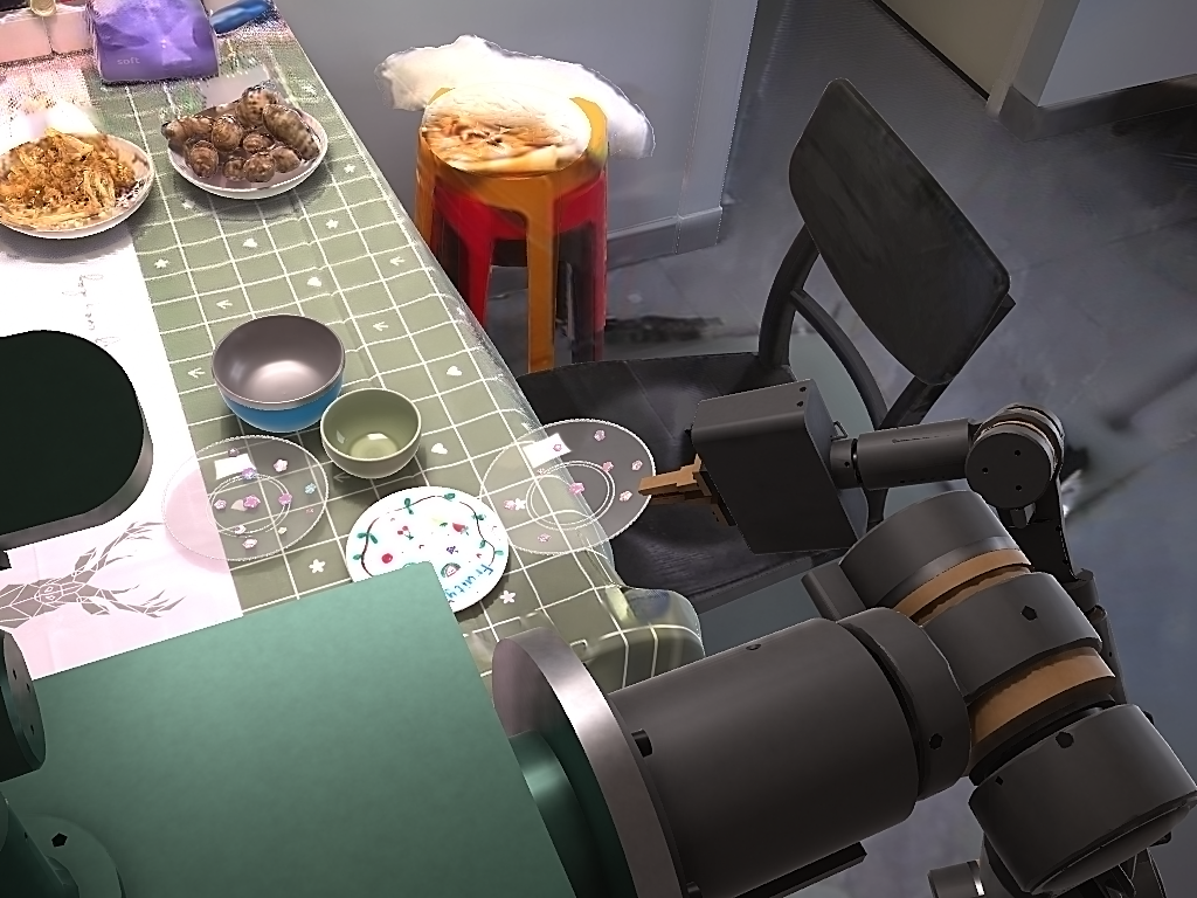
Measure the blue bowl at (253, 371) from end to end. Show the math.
Real span ≈ 12.3 cm
Edge pixels: (224, 400), (341, 341)
Span in the image = √((341 - 224)² + (400 - 341)²) = 131 px
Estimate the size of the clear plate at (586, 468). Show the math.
Real span ≈ 14.7 cm
Edge pixels: (481, 515), (653, 458)
Span in the image = √((653 - 481)² + (515 - 458)²) = 181 px
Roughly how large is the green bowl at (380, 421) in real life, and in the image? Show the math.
Real span ≈ 9.2 cm
Edge pixels: (320, 433), (421, 433)
Span in the image = 421 - 320 = 101 px
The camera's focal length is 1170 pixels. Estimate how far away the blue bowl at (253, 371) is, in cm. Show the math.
Depth = focal length · real span / span in the image = 1170 · 12.3 / 131 = 109.9 cm
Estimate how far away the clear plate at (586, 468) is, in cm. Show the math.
Depth = focal length · real span / span in the image = 1170 · 14.7 / 181 = 95.0 cm
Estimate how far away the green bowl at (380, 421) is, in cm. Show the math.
Depth = focal length · real span / span in the image = 1170 · 9.2 / 101 = 106.6 cm
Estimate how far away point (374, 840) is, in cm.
36.8
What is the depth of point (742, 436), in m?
0.83
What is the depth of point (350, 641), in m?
0.41
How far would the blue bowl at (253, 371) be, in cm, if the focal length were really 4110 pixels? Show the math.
Depth = focal length · real span / span in the image = 4110 · 12.3 / 131 = 385.9 cm
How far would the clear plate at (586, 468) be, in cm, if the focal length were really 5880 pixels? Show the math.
Depth = focal length · real span / span in the image = 5880 · 14.7 / 181 = 477.5 cm
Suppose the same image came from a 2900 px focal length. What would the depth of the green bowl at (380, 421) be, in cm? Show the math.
Depth = focal length · real span / span in the image = 2900 · 9.2 / 101 = 264.2 cm
